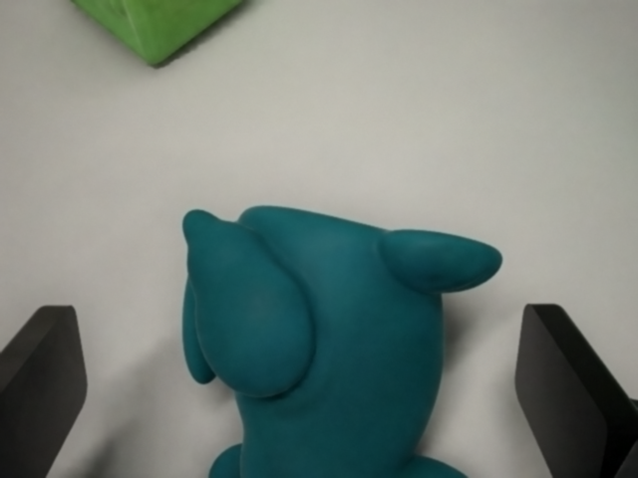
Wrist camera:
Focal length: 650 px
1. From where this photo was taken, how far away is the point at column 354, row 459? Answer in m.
0.117
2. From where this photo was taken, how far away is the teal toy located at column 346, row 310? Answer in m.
0.113
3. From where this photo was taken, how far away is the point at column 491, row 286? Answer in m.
0.166
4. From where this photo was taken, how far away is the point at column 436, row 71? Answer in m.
0.197
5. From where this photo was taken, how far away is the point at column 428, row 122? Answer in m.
0.188
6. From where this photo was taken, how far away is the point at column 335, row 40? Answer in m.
0.202
